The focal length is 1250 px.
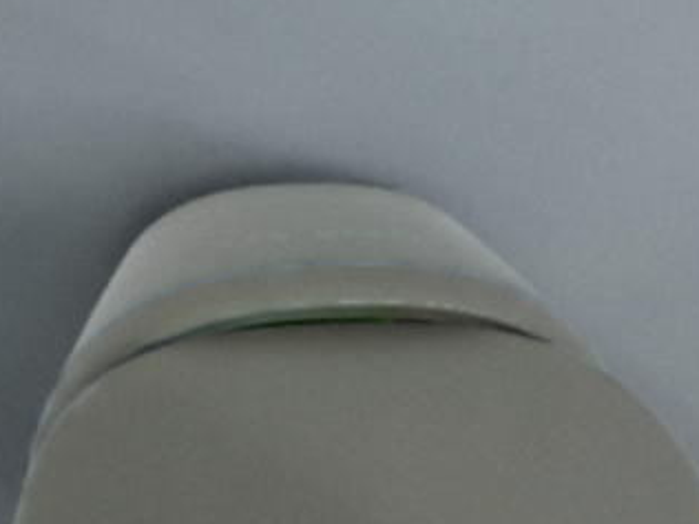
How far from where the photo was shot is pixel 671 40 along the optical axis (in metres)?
0.377

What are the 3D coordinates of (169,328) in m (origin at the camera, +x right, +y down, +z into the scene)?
(-0.035, 0.013, 0.239)

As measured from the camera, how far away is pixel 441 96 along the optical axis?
374 millimetres

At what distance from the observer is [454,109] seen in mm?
375

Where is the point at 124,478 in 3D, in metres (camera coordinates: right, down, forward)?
(-0.036, 0.035, 0.202)

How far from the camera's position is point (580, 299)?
395mm

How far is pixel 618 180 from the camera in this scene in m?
0.386

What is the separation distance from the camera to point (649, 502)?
0.201 metres

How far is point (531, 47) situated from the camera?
1.224 feet

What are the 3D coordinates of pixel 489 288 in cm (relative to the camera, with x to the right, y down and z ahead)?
(2.8, 0.5, 25.2)

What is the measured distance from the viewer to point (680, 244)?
1.292 feet

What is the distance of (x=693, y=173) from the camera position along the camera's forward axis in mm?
388
